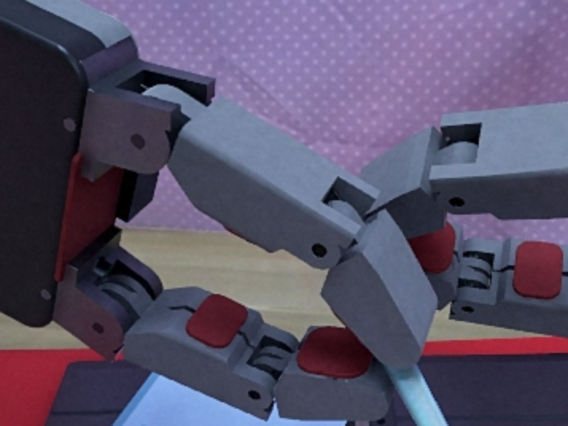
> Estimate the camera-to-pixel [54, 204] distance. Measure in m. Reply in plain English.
Somewhere near 0.296 m.
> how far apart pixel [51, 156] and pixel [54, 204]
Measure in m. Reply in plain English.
Looks like 0.022 m.
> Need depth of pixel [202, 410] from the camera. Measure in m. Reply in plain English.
Maybe 0.487 m.
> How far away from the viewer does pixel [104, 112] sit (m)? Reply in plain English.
Somewhere near 0.269 m.
